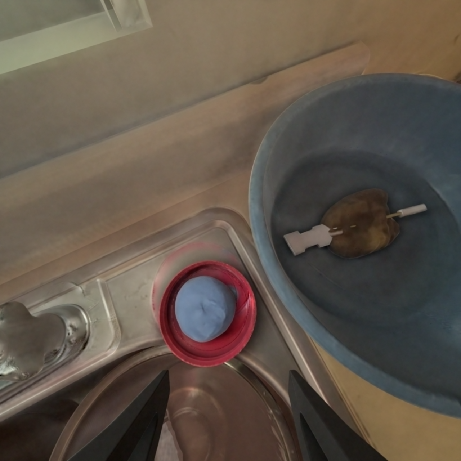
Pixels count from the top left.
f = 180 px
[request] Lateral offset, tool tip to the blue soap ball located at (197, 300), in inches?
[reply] 1.1 in to the left, more or less.
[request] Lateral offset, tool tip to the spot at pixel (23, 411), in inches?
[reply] 11.7 in to the left, more or less.
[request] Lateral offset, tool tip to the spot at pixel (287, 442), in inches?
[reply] 2.6 in to the right, more or less.
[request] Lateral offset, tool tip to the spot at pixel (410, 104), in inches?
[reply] 6.4 in to the right, more or less.
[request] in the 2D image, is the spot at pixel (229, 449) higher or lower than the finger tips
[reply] The spot at pixel (229, 449) is lower in the 2D image.
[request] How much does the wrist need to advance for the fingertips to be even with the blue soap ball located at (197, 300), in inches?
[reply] Still 2.6 in.
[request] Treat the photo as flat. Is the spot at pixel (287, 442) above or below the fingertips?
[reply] The spot at pixel (287, 442) appears below the fingertips in the photo.
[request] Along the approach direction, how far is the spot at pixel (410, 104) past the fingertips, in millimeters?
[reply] 100 mm more.
